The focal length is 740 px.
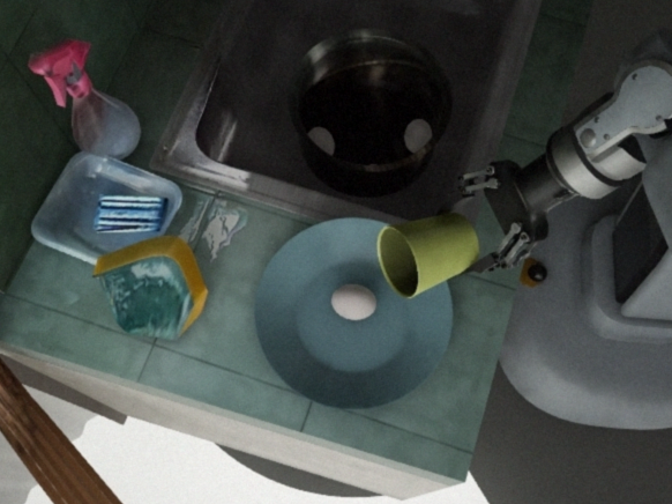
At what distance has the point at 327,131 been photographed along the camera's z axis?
1.101 meters

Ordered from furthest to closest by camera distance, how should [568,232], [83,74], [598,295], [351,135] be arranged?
[568,232], [598,295], [351,135], [83,74]

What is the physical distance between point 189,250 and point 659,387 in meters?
1.051

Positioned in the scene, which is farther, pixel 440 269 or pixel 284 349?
pixel 284 349

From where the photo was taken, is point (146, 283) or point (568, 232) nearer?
point (146, 283)

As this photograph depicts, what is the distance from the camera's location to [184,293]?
0.861 m

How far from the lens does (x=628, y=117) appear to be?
0.589m

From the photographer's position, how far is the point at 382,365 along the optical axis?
872 millimetres

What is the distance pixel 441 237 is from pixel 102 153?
44.7cm

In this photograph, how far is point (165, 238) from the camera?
0.865 metres

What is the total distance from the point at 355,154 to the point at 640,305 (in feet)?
2.091

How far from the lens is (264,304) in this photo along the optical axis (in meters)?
0.874

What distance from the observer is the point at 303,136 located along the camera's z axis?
100.0cm

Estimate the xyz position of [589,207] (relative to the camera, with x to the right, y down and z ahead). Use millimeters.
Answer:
(552, -97, 1596)

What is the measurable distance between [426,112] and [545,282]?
57.4 centimetres

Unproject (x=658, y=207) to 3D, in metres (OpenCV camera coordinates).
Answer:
(0.240, -0.033, 0.544)

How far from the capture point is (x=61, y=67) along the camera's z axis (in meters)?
0.789
